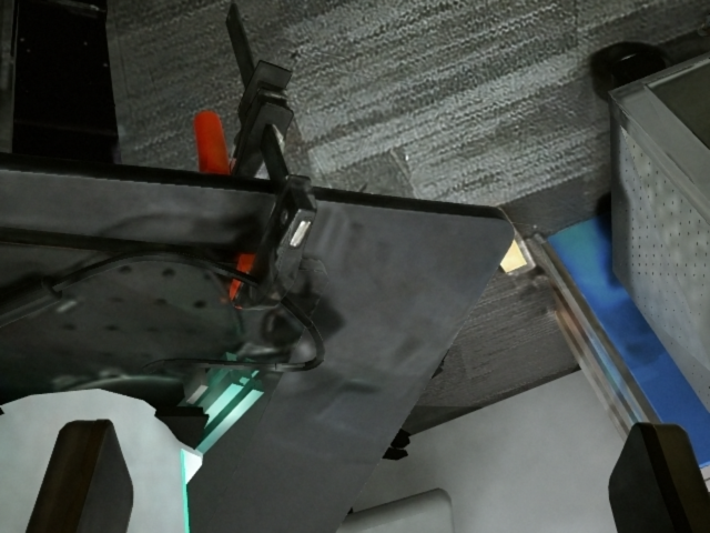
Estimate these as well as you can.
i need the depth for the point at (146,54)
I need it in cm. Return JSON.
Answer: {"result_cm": 126}
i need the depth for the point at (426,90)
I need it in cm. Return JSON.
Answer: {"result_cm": 144}
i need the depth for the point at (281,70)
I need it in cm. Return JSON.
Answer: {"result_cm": 52}
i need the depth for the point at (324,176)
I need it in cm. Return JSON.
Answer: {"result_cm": 152}
